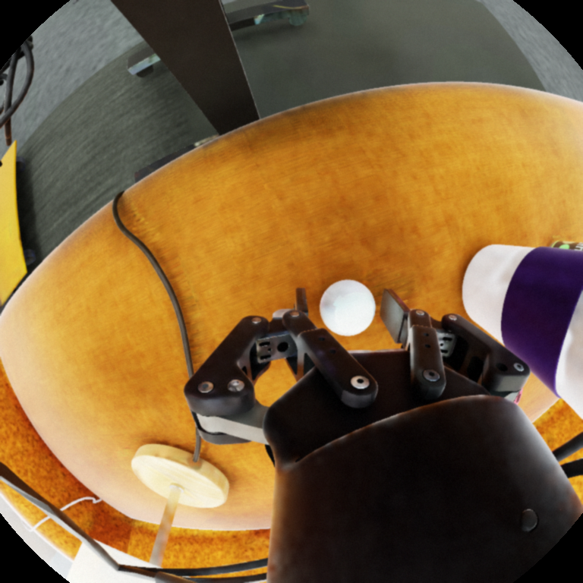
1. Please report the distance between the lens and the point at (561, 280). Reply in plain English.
That's 74 mm.
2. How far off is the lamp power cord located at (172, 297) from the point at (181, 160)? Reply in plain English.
Best guess: 133 mm.
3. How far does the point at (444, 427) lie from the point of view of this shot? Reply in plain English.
The camera is 33 mm from the point at (444, 427).
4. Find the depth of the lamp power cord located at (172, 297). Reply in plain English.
179 mm, roughly.
